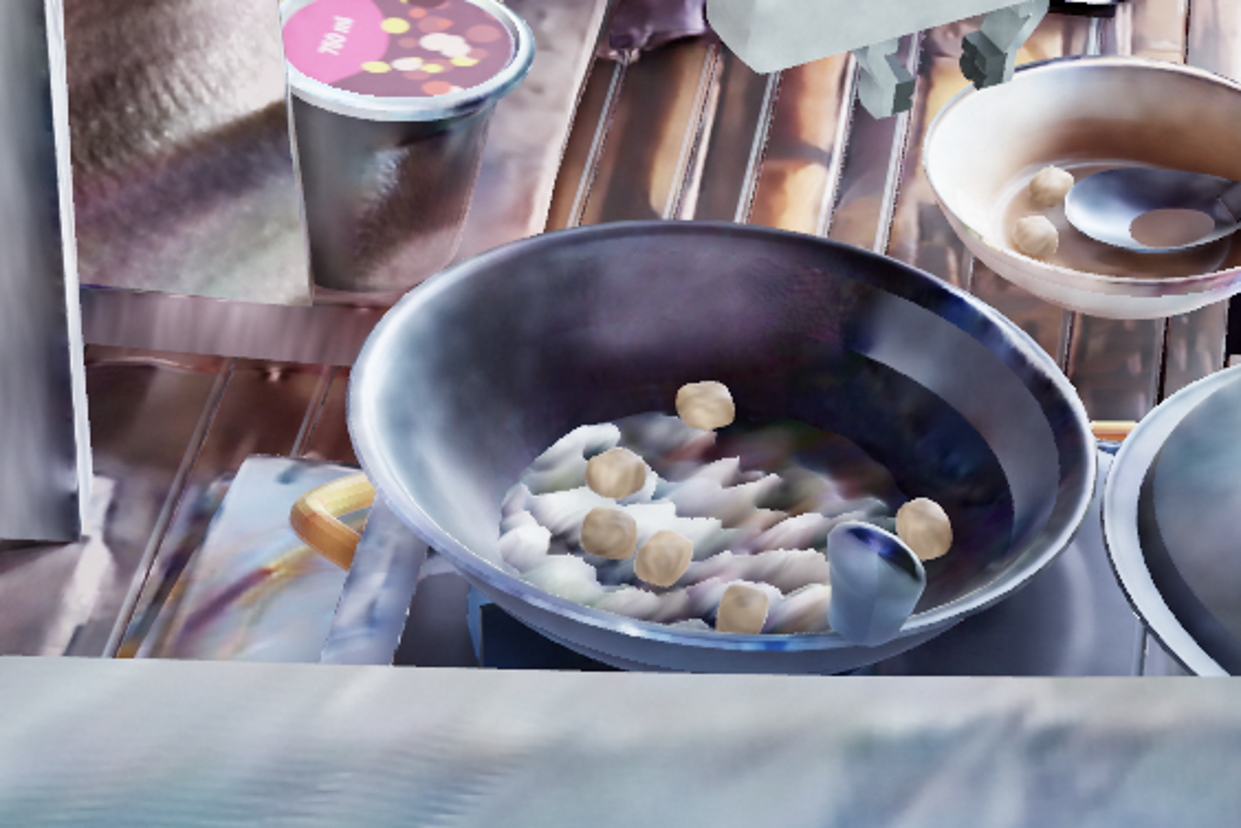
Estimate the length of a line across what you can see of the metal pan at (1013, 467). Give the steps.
True span ≈ 27.2 cm
Edge pixels: (352, 440), (1097, 453)
Apparent span = √((1097 − 352)² + (453 − 440)²) = 745 px
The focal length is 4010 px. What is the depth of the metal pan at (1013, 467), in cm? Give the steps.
Distance from the camera = focal length × true span / apparent span = 4010 × 27.2 / 745 = 146.4 cm
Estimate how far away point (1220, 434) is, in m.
1.253
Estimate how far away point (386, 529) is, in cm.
157.2
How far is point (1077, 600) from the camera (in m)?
1.523
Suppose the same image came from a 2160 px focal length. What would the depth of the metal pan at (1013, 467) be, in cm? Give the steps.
Distance from the camera = focal length × true span / apparent span = 2160 × 27.2 / 745 = 78.9 cm
